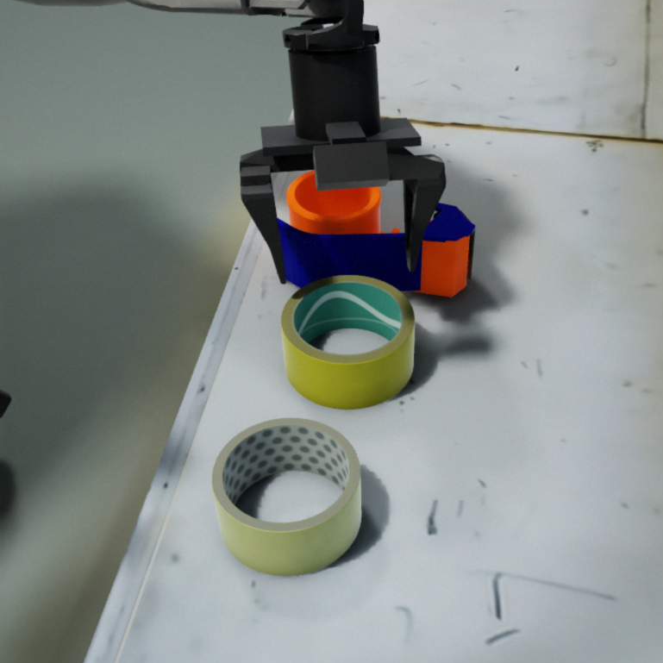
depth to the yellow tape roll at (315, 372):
27.0 inches.
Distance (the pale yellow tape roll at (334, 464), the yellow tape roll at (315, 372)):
3.0 inches.
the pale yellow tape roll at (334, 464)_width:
3.4 inches.
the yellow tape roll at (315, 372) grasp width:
3.6 inches.
